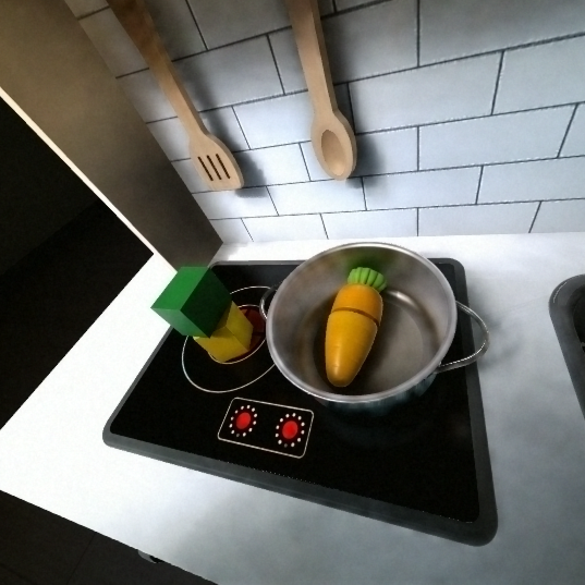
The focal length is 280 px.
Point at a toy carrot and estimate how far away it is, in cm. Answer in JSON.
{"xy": [346, 356], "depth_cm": 18.1}
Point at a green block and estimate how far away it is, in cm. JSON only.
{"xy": [199, 300], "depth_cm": 19.5}
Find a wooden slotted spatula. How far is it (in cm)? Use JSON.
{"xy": [139, 25], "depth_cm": 18.2}
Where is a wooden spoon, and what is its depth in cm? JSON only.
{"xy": [328, 131], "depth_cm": 20.7}
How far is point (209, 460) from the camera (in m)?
0.187
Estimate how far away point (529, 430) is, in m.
0.161
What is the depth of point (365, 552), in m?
0.143
